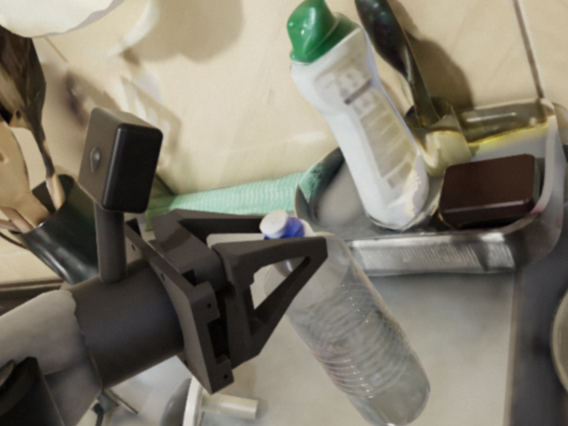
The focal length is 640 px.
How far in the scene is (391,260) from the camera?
0.59m

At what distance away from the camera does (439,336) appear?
542mm

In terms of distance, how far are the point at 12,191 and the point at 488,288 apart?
47.1cm

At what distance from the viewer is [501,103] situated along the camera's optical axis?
1.959ft

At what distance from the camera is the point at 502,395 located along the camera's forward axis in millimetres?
481

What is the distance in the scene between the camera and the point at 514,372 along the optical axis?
0.49 m

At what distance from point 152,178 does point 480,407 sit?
1.061 feet

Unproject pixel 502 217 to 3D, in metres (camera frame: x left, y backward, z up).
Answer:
(-0.183, -0.533, -0.004)

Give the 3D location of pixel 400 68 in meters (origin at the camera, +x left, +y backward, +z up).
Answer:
(-0.102, -0.563, 0.126)

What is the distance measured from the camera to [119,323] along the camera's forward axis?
12.38 inches

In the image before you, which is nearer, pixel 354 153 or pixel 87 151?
pixel 87 151

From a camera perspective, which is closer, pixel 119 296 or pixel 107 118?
pixel 107 118

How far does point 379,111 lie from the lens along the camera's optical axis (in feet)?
1.70

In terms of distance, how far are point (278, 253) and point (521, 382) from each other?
267mm

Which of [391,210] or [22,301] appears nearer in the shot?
[391,210]

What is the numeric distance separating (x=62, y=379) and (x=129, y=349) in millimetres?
34

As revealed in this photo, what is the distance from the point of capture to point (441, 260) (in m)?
0.57
